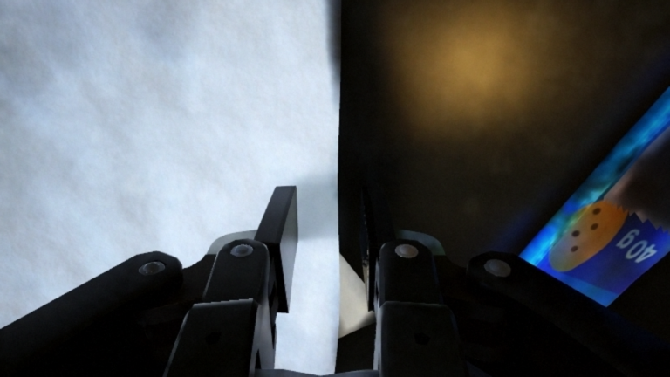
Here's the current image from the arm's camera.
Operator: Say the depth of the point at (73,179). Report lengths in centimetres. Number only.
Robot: 13.4
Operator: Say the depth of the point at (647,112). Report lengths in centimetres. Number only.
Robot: 13.2
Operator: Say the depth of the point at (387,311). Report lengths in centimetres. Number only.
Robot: 6.2
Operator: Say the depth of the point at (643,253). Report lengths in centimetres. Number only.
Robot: 13.8
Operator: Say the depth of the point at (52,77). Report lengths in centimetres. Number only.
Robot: 12.2
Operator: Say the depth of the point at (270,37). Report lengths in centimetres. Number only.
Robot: 12.2
